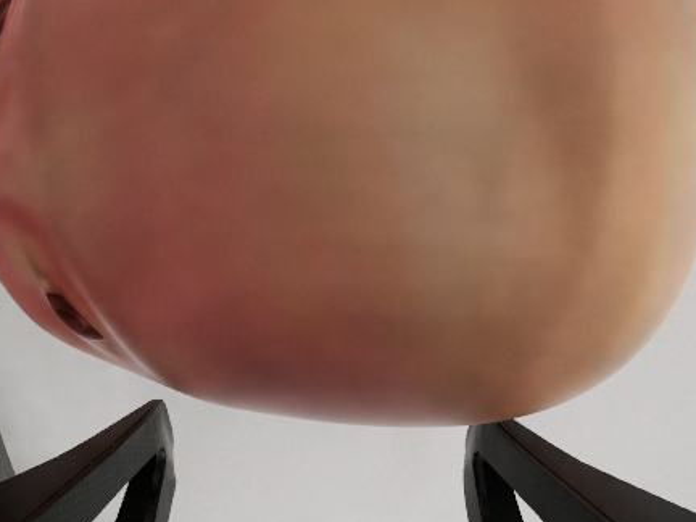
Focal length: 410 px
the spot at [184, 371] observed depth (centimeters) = 5.8
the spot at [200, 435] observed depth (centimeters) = 16.7
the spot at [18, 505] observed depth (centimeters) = 3.7
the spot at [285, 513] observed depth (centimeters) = 17.1
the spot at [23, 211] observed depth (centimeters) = 5.0
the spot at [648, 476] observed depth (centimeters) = 18.6
